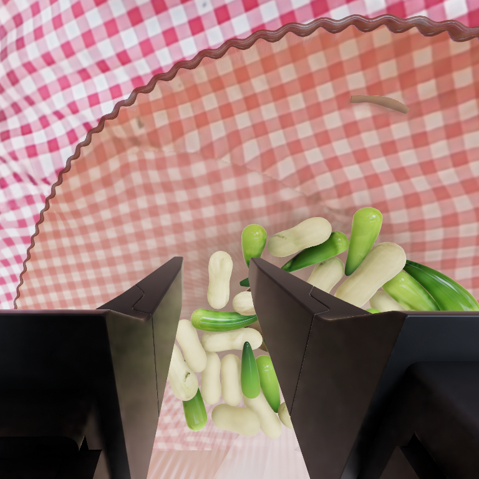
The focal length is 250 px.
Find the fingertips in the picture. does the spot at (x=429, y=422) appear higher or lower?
Lower
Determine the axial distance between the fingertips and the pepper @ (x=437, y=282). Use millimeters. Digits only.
6
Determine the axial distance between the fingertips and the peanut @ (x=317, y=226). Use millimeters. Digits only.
25
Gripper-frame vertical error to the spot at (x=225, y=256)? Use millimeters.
down 14
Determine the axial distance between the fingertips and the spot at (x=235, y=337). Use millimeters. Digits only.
35
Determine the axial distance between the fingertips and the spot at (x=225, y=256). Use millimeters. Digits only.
40
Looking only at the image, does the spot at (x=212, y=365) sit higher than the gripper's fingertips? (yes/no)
No
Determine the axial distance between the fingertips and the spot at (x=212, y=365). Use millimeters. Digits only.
31
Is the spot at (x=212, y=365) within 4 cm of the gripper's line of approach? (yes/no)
No
